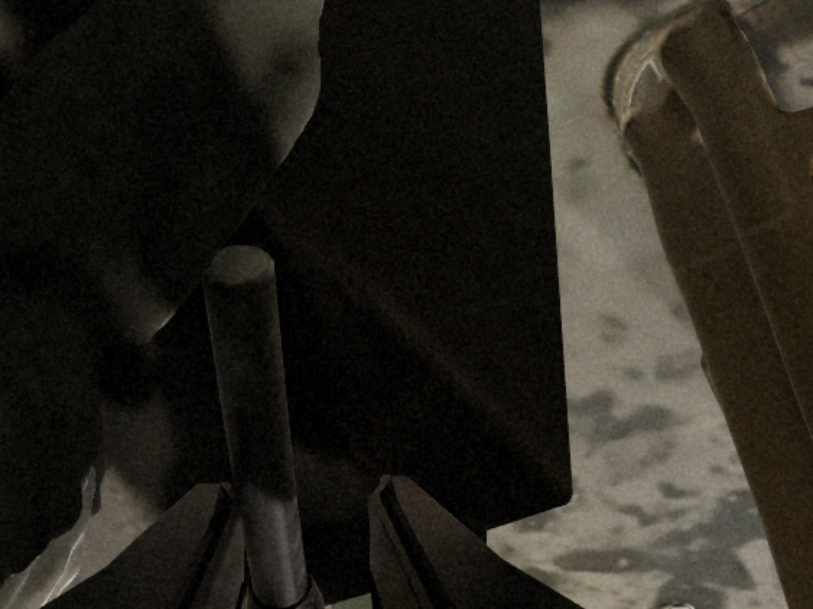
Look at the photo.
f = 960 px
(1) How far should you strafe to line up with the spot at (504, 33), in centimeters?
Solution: right by 4.1
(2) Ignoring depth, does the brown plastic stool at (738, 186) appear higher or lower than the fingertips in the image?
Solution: Higher
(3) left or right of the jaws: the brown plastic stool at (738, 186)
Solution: right
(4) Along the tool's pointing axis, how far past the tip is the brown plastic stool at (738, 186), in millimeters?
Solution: 222
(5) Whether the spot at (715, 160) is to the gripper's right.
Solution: Yes
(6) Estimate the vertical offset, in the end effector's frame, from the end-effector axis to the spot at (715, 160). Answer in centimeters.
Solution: down by 1.6
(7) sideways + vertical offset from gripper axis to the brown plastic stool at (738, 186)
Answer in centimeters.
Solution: right by 15.3; down by 1.9
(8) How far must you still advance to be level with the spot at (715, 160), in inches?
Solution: 9.6
